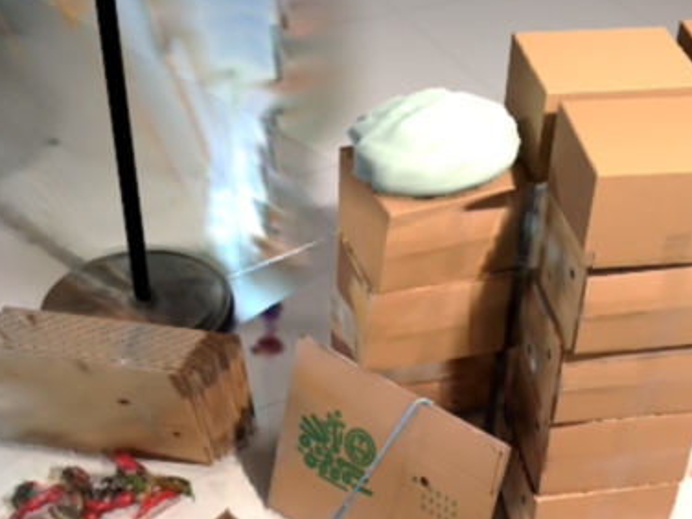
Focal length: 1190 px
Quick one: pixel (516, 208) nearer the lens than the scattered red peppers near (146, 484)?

yes

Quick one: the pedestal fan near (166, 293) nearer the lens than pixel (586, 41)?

no

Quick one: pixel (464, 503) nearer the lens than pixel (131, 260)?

yes

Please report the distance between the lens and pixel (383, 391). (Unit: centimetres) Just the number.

217

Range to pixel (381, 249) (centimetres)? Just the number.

203

